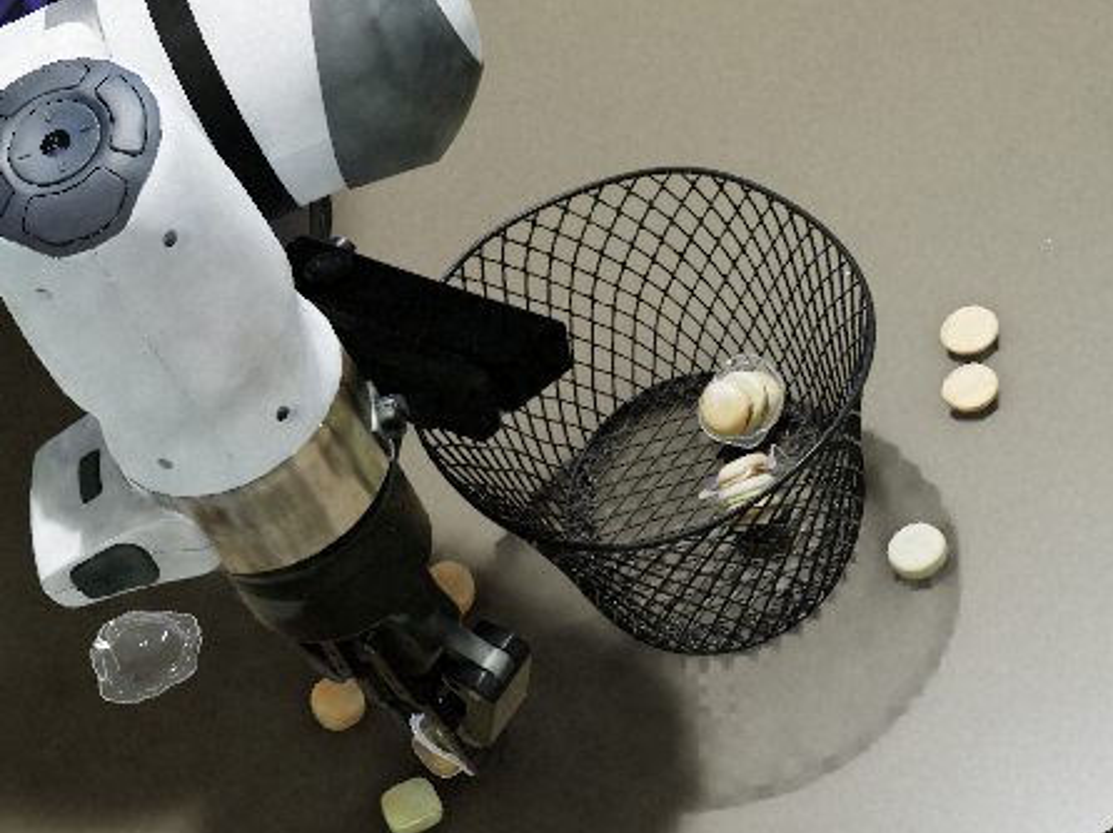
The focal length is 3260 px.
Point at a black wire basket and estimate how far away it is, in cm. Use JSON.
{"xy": [847, 422], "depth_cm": 123.5}
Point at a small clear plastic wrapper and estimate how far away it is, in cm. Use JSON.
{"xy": [168, 642], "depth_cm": 138.0}
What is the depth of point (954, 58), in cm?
145.4
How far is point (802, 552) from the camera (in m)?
1.27
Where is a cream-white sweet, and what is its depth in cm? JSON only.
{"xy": [909, 544], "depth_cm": 130.1}
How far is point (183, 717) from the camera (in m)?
1.38
